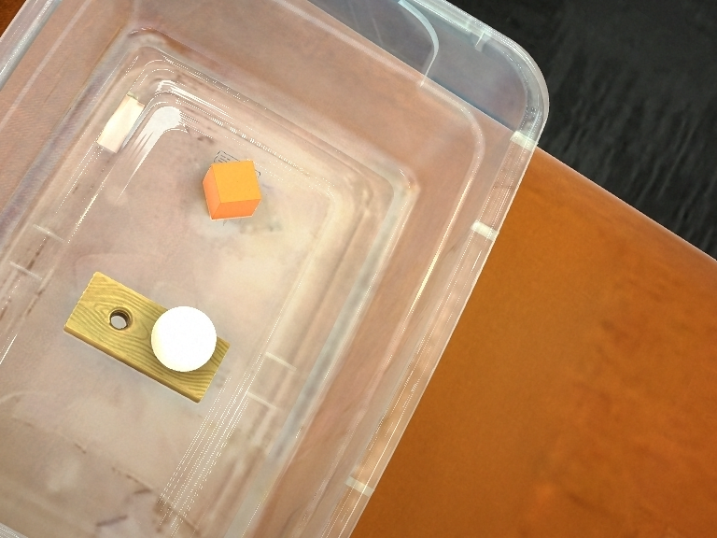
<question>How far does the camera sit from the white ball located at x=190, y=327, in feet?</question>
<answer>Approximately 3.9 ft</answer>
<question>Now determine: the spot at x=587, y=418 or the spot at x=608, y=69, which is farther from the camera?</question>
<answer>The spot at x=608, y=69</answer>
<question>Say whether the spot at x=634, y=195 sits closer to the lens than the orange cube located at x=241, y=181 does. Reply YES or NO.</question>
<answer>NO</answer>
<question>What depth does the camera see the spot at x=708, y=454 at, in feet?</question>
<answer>Approximately 4.3 ft</answer>
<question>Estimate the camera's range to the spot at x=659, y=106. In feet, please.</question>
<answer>Approximately 6.5 ft</answer>
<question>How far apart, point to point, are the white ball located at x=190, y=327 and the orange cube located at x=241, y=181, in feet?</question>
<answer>Approximately 0.4 ft</answer>
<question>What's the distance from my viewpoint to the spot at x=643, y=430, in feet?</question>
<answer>Approximately 4.3 ft</answer>
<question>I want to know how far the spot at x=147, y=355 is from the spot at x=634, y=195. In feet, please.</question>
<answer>Approximately 2.7 ft</answer>
